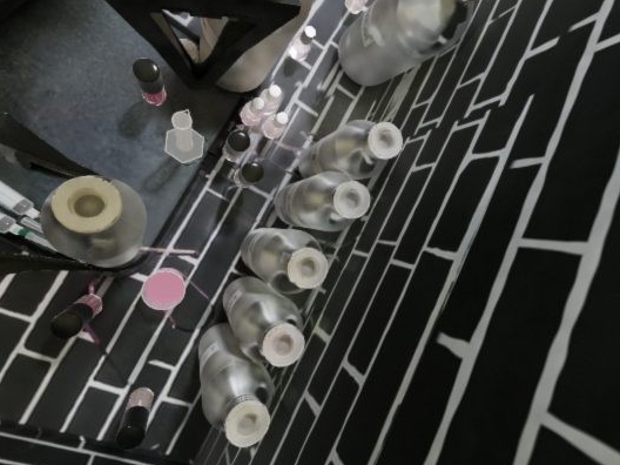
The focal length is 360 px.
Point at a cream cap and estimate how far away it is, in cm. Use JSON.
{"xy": [82, 204], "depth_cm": 22.7}
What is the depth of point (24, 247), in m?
0.394
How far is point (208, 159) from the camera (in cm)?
47.0
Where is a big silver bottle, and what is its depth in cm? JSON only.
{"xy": [408, 36], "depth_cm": 38.9}
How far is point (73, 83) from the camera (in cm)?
41.3
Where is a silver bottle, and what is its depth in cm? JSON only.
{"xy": [316, 203], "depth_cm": 35.2}
